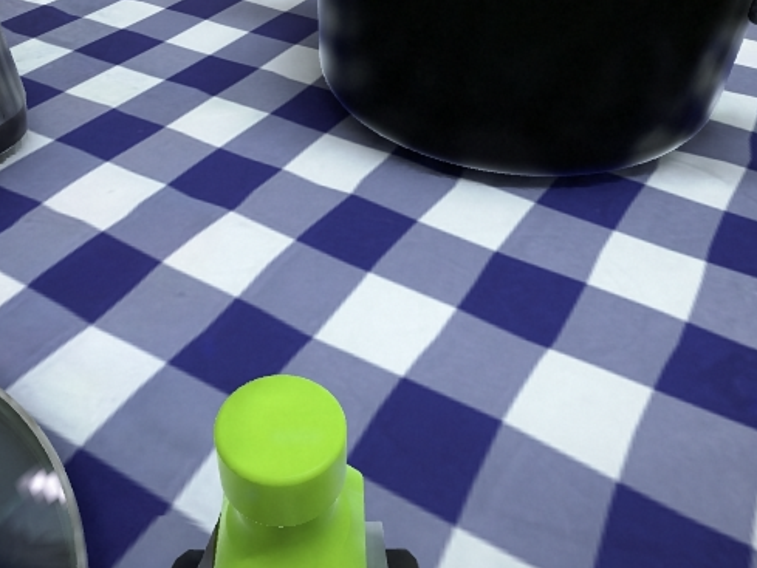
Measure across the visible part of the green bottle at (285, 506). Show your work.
Actual size ≈ 2.8 cm
Opposite edges: (221, 506), (363, 506)
Size in pixels = 363 − 221 = 142 px
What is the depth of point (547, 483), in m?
0.240
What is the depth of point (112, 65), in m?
0.478
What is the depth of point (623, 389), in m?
0.271
